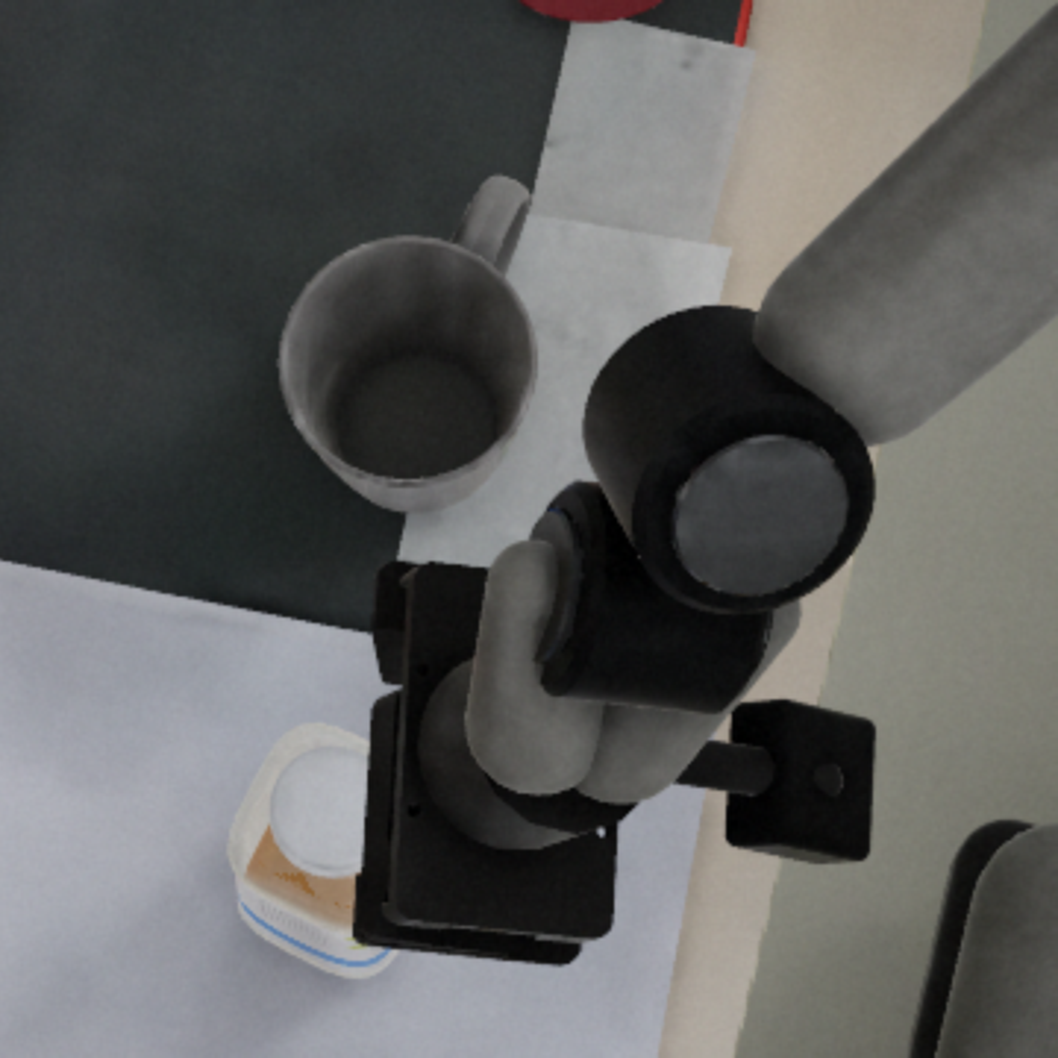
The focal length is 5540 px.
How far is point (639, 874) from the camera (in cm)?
187.6
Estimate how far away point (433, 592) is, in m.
1.56
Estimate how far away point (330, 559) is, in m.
1.90
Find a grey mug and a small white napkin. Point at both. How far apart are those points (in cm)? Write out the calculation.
Grey mug: at (433, 386), depth ≈ 190.9 cm
Small white napkin: at (656, 171), depth ≈ 192.4 cm
Offset across the image ≈ 10.8 cm
Depth offset = 192.4 - 190.9 = 1.5 cm
Straight-line distance = sqrt(offset across the image^2 + depth offset^2) = sqrt(10.8^2 + 1.5^2) = 10.9 cm
